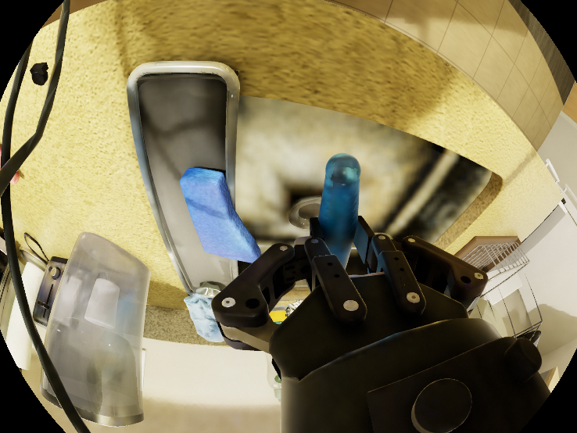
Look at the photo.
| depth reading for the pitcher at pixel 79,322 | 154 mm |
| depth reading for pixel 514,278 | 787 mm |
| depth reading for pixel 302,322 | 71 mm |
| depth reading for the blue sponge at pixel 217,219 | 200 mm |
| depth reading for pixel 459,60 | 704 mm |
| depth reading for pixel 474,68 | 715 mm |
